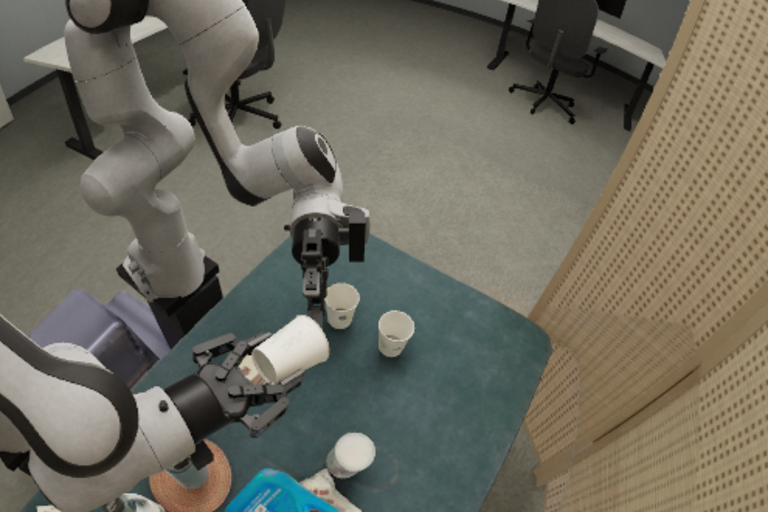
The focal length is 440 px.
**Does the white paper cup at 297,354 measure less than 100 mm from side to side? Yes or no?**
yes

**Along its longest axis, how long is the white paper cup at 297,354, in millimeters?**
101 mm

